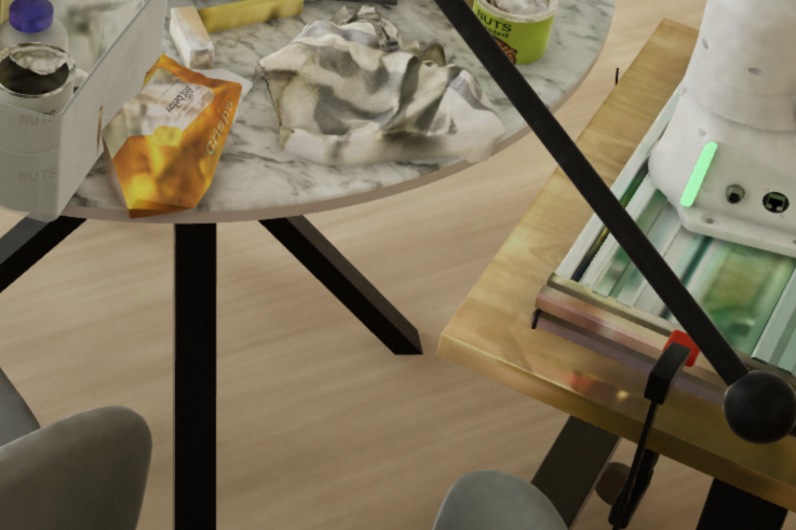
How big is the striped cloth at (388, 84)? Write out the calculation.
True size ~ 19.9 cm
Edge pixels: (267, 87), (477, 82)
Size in pixels = sqrt((477 - 267)**2 + (87 - 82)**2) = 210 px
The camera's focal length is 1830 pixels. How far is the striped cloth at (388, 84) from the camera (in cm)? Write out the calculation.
Depth = focal length * true size / size in pixels = 1830 * 19.9 / 210 = 173.4 cm
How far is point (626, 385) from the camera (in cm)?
155.8
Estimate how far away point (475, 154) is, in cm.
174.9
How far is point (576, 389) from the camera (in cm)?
154.9
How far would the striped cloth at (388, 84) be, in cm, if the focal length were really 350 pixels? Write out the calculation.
Depth = focal length * true size / size in pixels = 350 * 19.9 / 210 = 33.2 cm
